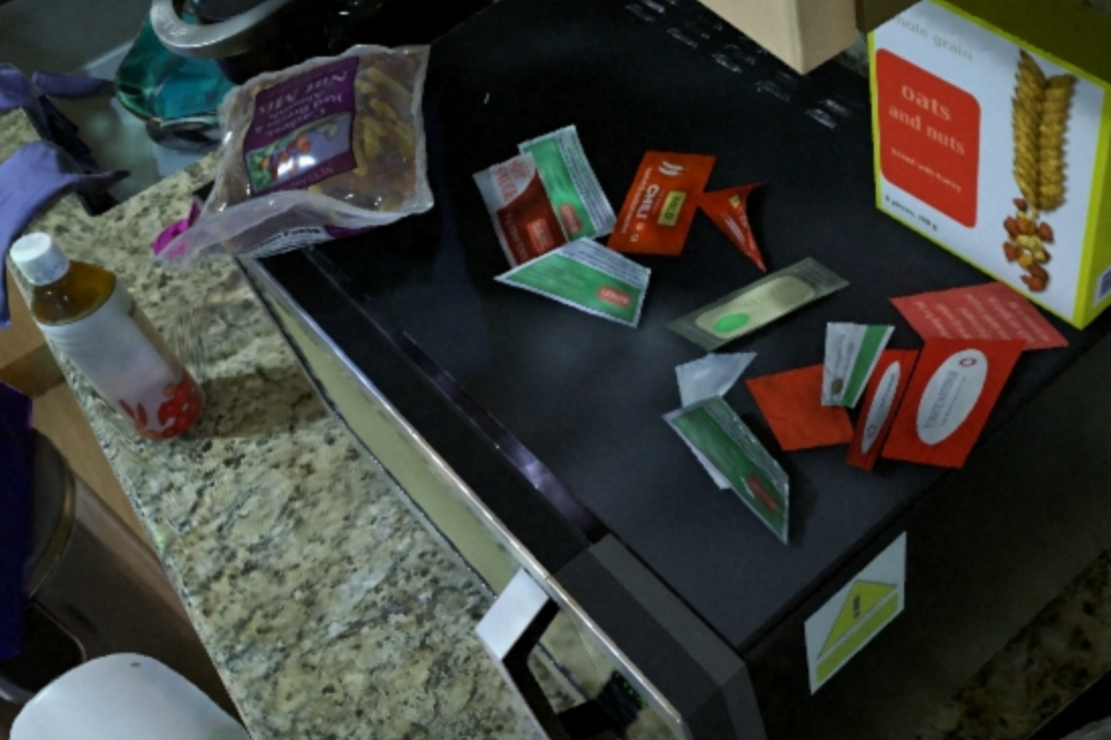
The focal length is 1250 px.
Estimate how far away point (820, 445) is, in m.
0.59
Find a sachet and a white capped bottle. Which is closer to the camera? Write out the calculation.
Sachet: at (588, 217), depth ~ 70.3 cm
White capped bottle: at (63, 313), depth ~ 92.7 cm
Depths: 70.3 < 92.7
Closer: sachet
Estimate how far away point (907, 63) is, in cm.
57.5
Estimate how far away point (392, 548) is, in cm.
94.9
